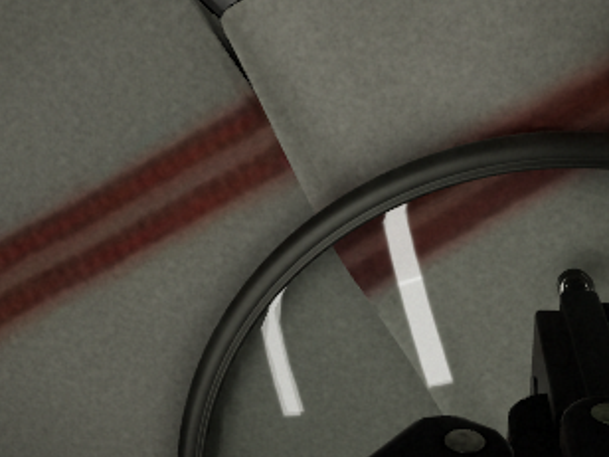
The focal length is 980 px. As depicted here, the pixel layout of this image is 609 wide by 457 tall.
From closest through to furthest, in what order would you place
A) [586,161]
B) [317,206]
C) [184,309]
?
[586,161] → [317,206] → [184,309]

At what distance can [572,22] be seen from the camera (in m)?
0.270

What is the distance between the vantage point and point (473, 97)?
0.281m

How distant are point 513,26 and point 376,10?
3.9cm

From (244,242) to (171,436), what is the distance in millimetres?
74

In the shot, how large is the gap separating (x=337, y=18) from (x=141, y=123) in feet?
0.218

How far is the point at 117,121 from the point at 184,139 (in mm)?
21

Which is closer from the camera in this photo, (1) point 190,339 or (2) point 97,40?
(2) point 97,40

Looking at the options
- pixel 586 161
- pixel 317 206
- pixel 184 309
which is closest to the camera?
pixel 586 161

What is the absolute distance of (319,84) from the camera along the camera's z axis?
28.6cm

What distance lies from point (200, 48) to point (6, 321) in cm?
11.1

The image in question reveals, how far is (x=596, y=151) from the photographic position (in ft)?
0.888

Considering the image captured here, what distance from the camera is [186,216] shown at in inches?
11.91

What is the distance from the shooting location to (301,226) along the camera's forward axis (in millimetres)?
293

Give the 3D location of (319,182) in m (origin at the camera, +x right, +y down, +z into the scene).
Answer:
(0.004, -0.014, 0.292)

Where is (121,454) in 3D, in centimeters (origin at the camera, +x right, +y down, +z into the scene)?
(-6.0, 7.5, 33.4)

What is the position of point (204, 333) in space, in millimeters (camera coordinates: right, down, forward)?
(-32, 33, 315)

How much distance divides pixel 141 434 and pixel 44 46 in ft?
0.424

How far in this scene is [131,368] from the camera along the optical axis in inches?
12.70

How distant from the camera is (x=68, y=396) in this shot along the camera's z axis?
329 millimetres

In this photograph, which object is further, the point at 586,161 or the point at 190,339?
the point at 190,339

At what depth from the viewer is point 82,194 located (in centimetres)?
30.5
